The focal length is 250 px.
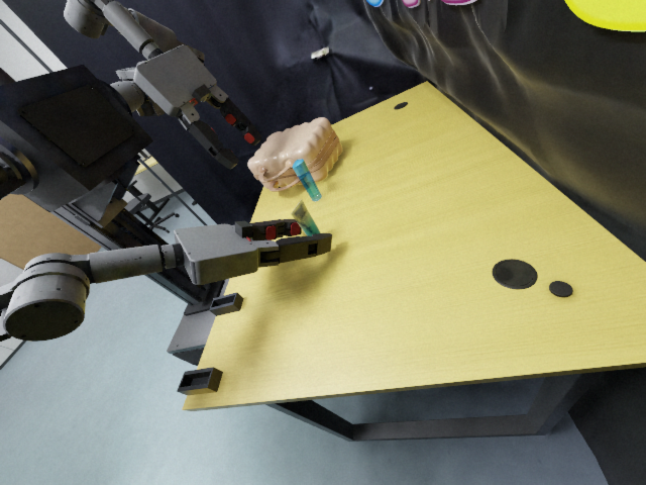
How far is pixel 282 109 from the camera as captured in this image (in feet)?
4.779

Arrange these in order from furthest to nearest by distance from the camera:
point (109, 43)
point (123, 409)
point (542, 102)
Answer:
point (123, 409)
point (109, 43)
point (542, 102)

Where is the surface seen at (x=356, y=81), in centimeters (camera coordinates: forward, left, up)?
(133.2, -18.2, 86.9)

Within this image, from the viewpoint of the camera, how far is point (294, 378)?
1.409ft

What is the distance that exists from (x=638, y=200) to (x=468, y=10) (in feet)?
1.195

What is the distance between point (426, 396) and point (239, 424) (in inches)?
34.21

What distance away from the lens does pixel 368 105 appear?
1387mm

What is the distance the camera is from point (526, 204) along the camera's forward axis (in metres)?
0.467

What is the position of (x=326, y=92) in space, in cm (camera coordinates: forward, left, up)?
(137.0, -2.0, 83.2)

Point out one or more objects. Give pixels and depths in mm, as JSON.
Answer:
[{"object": "small black disc", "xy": [556, 288], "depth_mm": 349}, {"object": "blue green bottle", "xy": [310, 187], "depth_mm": 760}]

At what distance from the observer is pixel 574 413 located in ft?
2.379

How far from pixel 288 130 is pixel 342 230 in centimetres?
54.2

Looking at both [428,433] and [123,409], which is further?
[123,409]

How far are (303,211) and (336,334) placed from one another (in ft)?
0.932

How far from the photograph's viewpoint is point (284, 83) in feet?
4.480

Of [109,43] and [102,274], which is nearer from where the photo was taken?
[102,274]

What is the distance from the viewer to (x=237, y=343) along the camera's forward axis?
0.537 metres

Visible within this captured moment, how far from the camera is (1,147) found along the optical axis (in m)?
0.515
